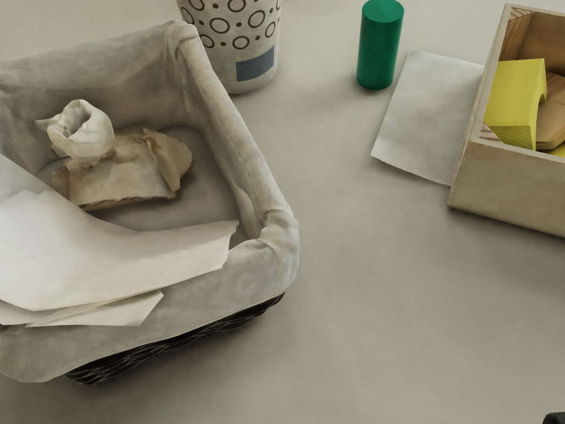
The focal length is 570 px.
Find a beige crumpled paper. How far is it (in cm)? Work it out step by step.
Pixel: (172, 167)
Edge pixels: (155, 161), (184, 143)
Apparent span = √((184 - 155)² + (161 - 143)²) = 34 px
True span ≈ 2.1 cm
Distance = focal length · true span / apparent span = 570 · 2.1 / 34 = 35.2 cm
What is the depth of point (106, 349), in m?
0.250
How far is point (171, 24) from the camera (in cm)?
33.7
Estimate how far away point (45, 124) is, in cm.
32.1
